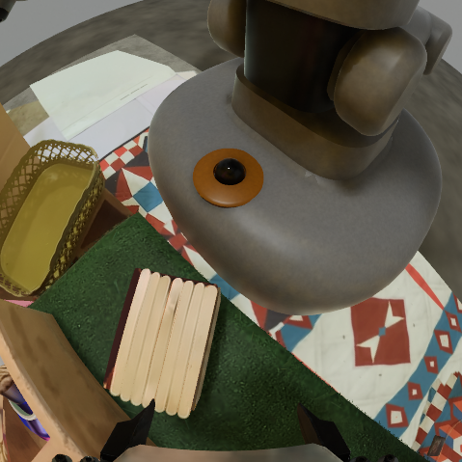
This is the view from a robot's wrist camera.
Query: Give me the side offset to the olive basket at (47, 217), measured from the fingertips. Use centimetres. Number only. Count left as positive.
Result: 31.9
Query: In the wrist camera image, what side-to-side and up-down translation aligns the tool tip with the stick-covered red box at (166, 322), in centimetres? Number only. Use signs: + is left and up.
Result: (4.6, 4.3)
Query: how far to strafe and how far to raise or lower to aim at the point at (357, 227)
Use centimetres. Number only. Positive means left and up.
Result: (-17.2, 12.1)
